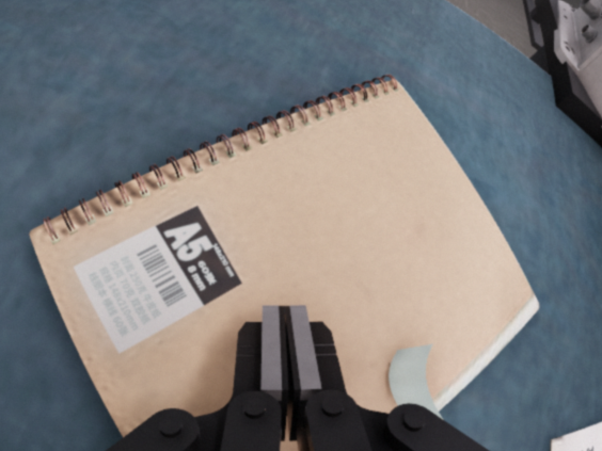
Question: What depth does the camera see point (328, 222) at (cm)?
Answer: Its depth is about 17.7 centimeters.

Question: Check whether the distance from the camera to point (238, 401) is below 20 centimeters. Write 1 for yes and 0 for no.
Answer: 1

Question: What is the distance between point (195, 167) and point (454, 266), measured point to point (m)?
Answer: It's about 0.131 meters.

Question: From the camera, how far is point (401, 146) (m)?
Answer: I'd estimate 0.207 meters.

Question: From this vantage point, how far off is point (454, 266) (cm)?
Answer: Maybe 19.1 centimeters.

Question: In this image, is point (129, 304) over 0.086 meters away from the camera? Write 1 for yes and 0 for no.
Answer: 1

